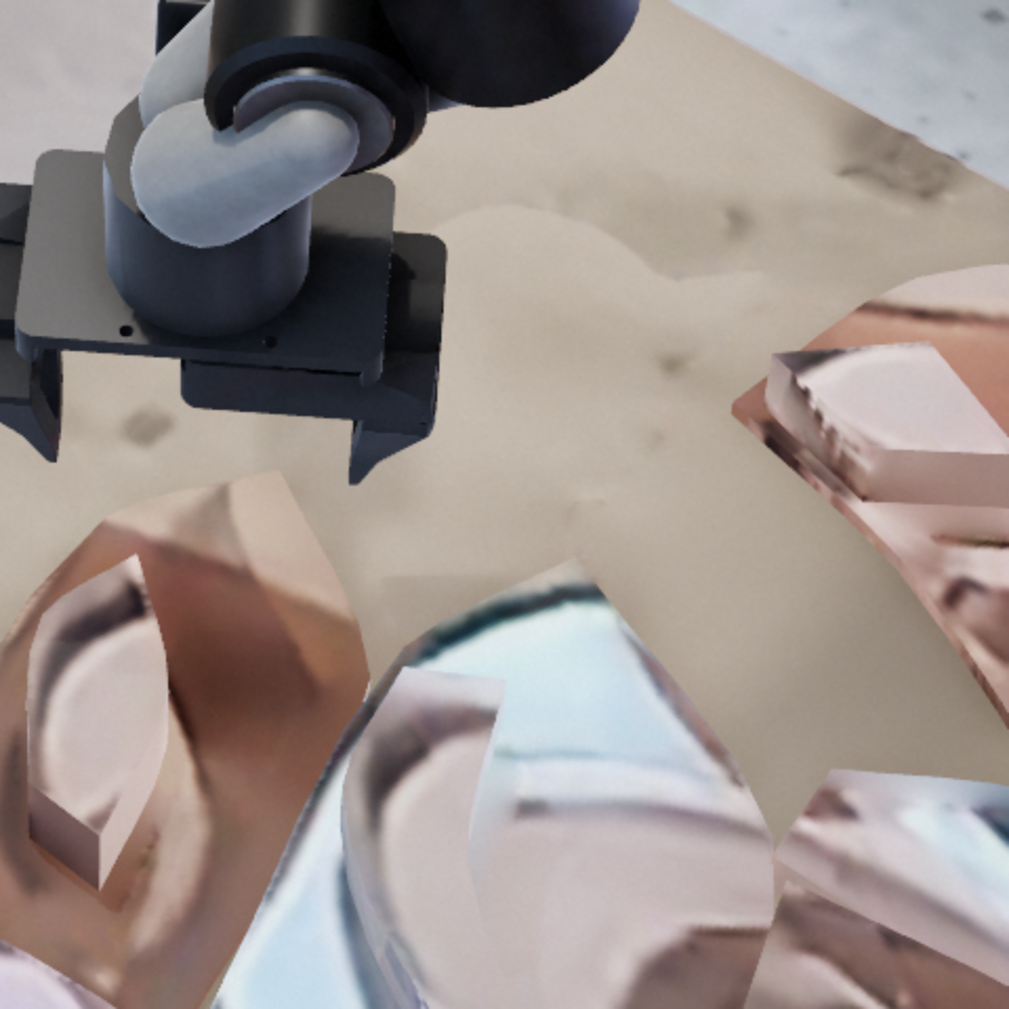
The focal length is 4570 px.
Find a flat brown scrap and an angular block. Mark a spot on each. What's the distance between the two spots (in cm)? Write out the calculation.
Flat brown scrap: at (951, 585), depth ≈ 139.2 cm
Angular block: at (886, 429), depth ≈ 139.9 cm
Gap across the image ≈ 5.1 cm
Depth gap = 139.9 - 139.2 = 0.7 cm
Distance = √(gap across the image² + depth gap²) = √(5.1² + 0.7²) = 5.1 cm
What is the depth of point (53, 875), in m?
1.307
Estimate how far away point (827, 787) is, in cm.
132.7
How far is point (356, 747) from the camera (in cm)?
130.6
